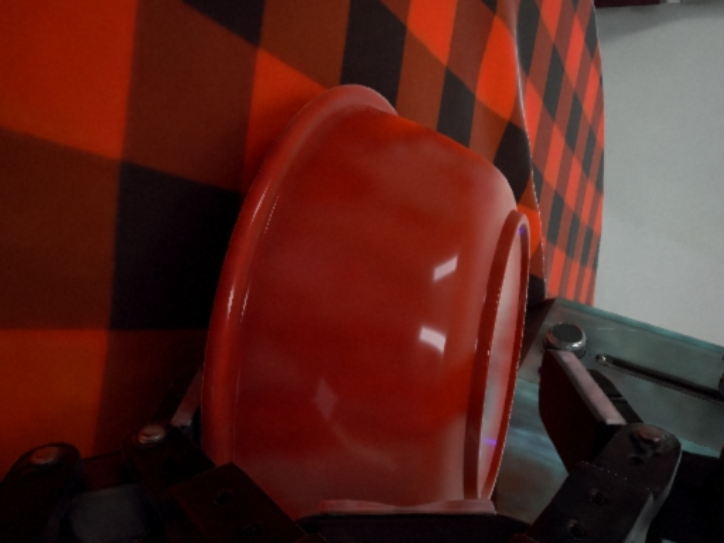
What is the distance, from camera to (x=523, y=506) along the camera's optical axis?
377 millimetres

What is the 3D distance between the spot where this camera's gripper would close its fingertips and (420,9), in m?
0.15

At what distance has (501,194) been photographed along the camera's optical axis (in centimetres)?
16.1

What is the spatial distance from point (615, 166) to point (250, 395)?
961 mm

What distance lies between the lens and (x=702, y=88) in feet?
3.05

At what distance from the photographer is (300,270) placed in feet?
0.42

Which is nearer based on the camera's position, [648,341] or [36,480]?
[36,480]

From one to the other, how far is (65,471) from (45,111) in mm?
71

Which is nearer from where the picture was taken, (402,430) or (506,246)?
(402,430)

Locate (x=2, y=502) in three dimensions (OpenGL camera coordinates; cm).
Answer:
(-6.2, -4.0, -9.9)

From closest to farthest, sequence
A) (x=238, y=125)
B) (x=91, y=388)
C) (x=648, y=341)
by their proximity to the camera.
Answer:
(x=91, y=388), (x=238, y=125), (x=648, y=341)

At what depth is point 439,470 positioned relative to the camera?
0.14 metres

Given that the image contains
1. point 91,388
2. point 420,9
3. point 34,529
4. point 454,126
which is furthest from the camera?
point 454,126

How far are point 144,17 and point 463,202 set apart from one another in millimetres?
86

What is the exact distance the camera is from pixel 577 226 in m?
0.57

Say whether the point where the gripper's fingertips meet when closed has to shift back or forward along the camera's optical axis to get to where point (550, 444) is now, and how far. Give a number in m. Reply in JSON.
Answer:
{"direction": "forward", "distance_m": 0.173}

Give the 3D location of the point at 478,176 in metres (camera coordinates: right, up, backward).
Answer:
(0.032, 0.026, -0.155)

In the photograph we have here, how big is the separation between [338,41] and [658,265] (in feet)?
2.72

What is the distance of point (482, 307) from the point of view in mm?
140

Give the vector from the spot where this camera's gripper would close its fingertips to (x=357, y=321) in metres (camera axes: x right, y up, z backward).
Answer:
(-0.009, 0.015, 0.048)

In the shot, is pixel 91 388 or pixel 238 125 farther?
pixel 238 125

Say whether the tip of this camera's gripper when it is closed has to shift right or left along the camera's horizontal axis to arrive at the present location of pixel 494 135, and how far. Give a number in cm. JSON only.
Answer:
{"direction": "right", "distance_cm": 6.7}

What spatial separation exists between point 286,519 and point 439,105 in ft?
0.70

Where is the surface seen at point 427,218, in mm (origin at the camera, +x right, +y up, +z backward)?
(16, 13, -137)

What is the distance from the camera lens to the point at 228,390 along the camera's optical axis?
4.97 inches

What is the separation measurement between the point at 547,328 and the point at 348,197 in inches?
11.96

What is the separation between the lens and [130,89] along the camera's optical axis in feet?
0.43
